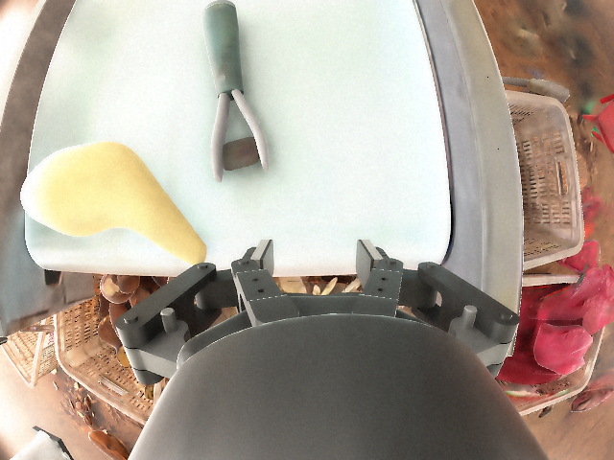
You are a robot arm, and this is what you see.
What's the camera's distance to the peeled root at pixel (129, 195), in mm? Reply in plain English. -> The peeled root at pixel (129, 195) sits 172 mm from the camera.
Distance of pixel (495, 237) from the lens, in mm? Reply in plain English. -> Pixel (495, 237) appears at a camera distance of 174 mm.
Which of the reddish-brown root at pixel (97, 439) and pixel (424, 277) is at the greater distance from the camera? Reply in plain English. -> Between the reddish-brown root at pixel (97, 439) and pixel (424, 277), the more distant from the lens is the reddish-brown root at pixel (97, 439).
